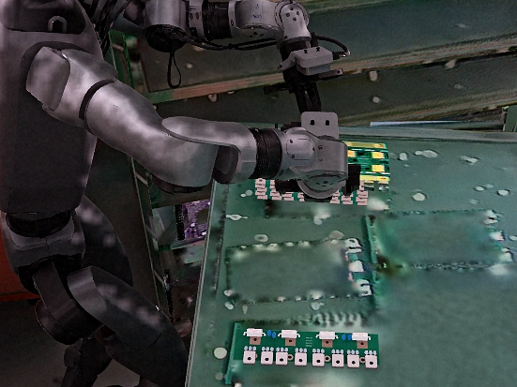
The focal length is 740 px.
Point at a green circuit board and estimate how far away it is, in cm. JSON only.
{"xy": [260, 339], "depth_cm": 94.0}
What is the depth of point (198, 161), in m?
0.75
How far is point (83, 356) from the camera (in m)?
1.54
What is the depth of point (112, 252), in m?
1.38
